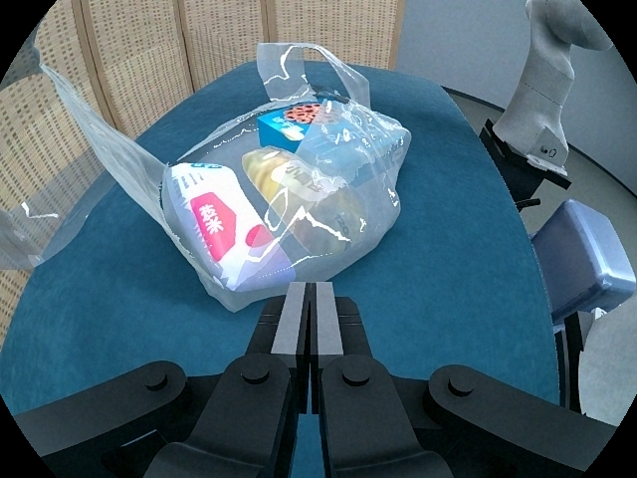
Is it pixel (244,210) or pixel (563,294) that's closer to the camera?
pixel (244,210)
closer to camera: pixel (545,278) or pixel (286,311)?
pixel (286,311)
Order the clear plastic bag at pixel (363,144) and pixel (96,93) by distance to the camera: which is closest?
clear plastic bag at pixel (363,144)
